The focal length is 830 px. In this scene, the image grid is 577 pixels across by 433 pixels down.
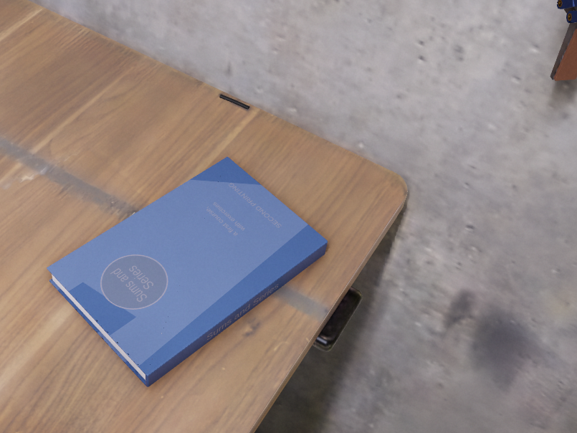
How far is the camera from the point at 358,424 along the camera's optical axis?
4.653 ft

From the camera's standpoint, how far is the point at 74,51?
108.1cm

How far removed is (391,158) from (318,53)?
15.3 cm

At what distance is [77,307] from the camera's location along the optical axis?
83.2 centimetres

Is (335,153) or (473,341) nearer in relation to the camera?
(335,153)

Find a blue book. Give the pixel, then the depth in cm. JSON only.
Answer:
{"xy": [223, 230], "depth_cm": 88.7}

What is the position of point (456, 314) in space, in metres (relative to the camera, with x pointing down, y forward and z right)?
(0.129, 1.109, 0.223)

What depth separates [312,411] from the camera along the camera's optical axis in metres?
1.472

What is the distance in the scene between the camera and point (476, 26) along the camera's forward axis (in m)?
0.821

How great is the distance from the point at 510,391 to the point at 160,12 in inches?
27.12

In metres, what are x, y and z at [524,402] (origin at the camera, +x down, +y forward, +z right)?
(0.255, 1.155, 0.324)

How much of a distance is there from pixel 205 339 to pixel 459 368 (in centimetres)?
49.5

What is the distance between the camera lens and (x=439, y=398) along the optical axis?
4.101ft

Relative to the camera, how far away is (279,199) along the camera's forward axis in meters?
0.955

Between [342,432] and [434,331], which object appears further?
[342,432]

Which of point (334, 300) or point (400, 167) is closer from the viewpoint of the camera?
point (334, 300)

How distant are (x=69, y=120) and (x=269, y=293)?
344 mm

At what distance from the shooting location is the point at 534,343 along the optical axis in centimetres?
106.9
